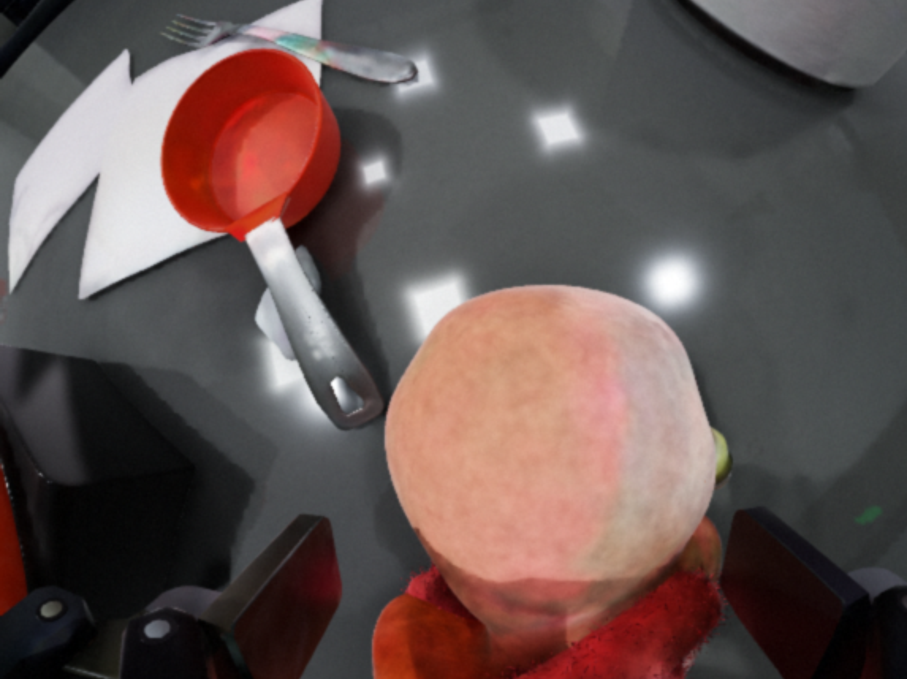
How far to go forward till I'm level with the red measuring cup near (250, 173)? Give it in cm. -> 6.7 cm
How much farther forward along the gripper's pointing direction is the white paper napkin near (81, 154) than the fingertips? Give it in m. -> 0.091 m
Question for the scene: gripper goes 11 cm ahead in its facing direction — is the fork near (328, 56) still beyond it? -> nope
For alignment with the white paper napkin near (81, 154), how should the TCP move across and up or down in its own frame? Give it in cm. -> 29.9 cm to the left; 16.7 cm up
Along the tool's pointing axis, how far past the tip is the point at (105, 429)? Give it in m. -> 0.023 m
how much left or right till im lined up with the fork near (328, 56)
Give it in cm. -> 9.3 cm to the left
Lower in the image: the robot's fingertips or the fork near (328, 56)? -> the robot's fingertips
